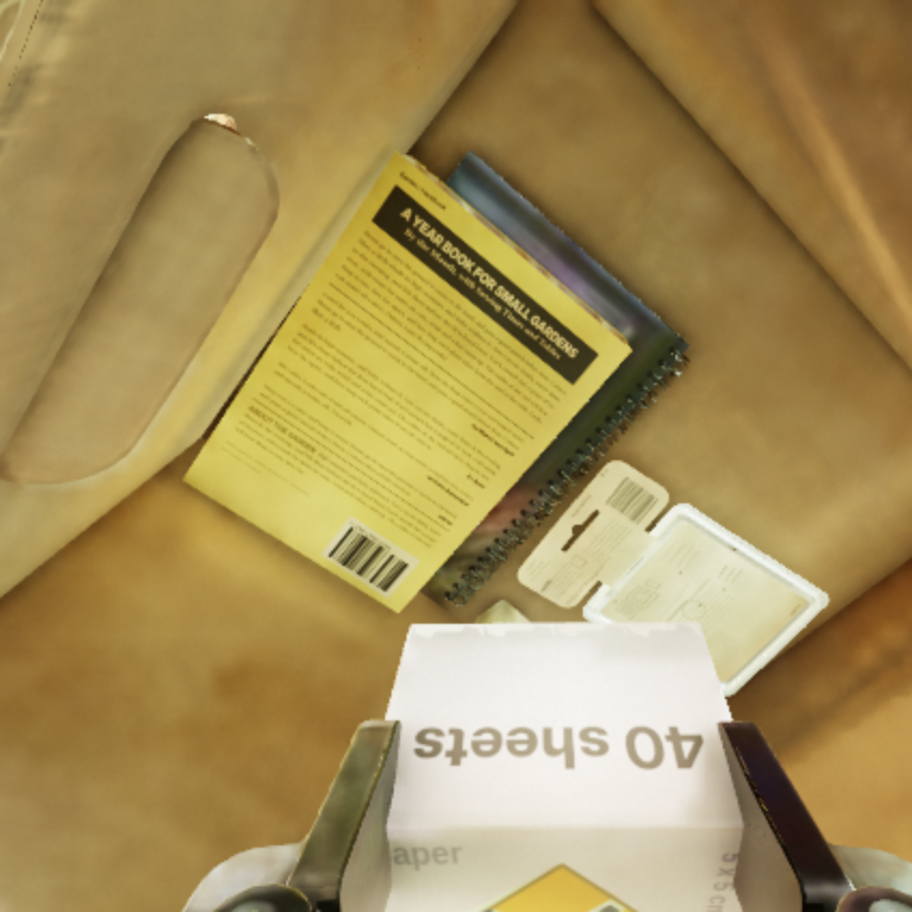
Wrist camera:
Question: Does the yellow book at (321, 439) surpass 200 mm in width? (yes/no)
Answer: No

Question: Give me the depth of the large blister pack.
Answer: Around 383 mm

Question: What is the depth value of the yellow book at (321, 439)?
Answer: Around 326 mm

